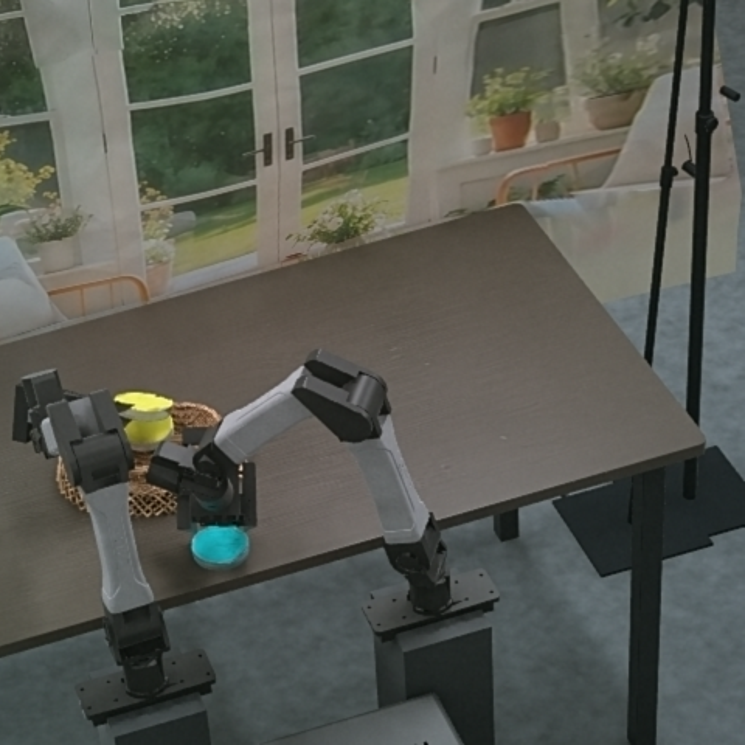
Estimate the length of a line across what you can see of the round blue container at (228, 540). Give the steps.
Actual span ≈ 8.6 cm
Edges: (192, 548), (247, 548)
Apparent span = 247 - 192 = 55 px
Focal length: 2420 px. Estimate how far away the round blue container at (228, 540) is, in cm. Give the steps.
Distance = focal length · actual span / apparent span = 2420 · 8.6 / 55 = 378.4 cm
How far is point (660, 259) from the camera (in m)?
4.459
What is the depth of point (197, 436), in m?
3.670
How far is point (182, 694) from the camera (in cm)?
352.0
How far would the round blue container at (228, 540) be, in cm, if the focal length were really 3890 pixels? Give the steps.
Distance = focal length · actual span / apparent span = 3890 · 8.6 / 55 = 608.3 cm
